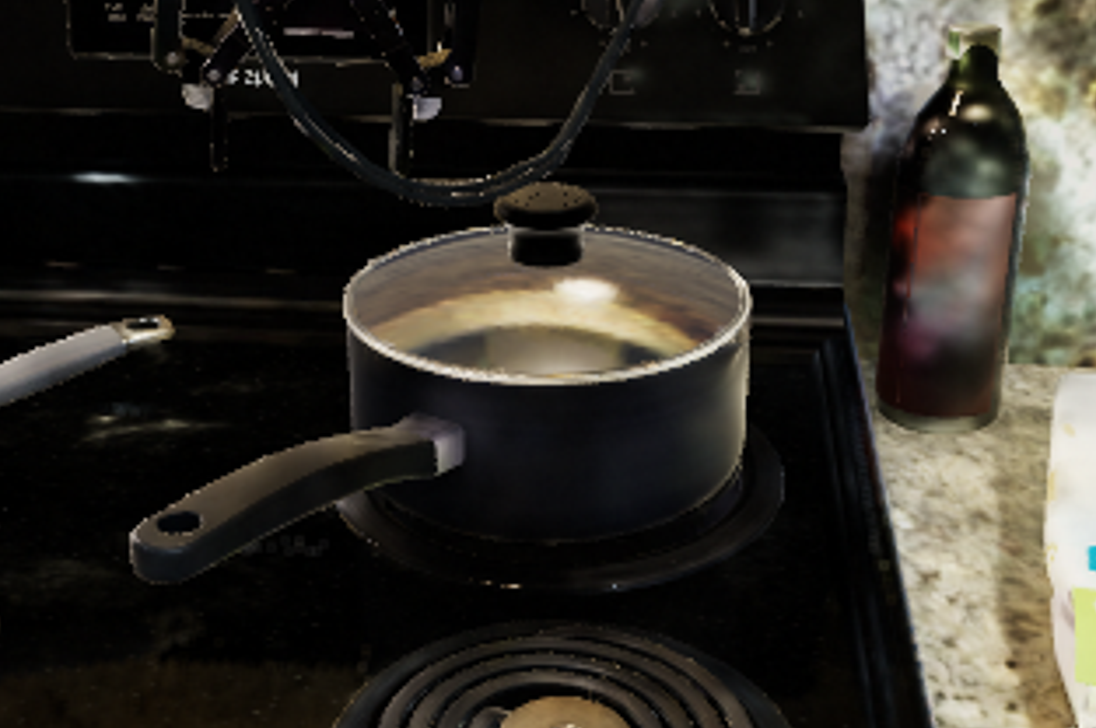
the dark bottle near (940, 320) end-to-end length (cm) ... 24.2
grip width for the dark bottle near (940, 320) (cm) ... 7.9
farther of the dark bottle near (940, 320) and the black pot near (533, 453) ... dark bottle
